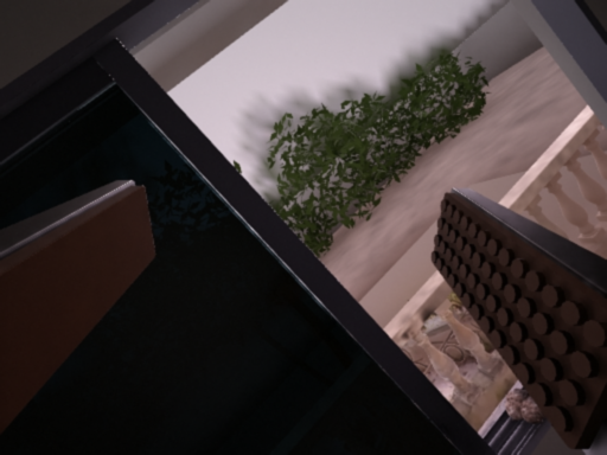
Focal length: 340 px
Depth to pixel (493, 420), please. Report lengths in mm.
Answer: Roughly 854 millimetres
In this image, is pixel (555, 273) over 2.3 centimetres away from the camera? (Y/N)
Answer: Y
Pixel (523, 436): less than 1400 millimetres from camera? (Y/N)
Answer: Y
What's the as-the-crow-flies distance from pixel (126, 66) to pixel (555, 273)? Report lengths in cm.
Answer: Roughly 73.4 centimetres
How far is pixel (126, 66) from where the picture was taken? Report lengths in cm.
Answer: Roughly 61.8 centimetres
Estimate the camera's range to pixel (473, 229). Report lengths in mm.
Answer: Roughly 70 millimetres
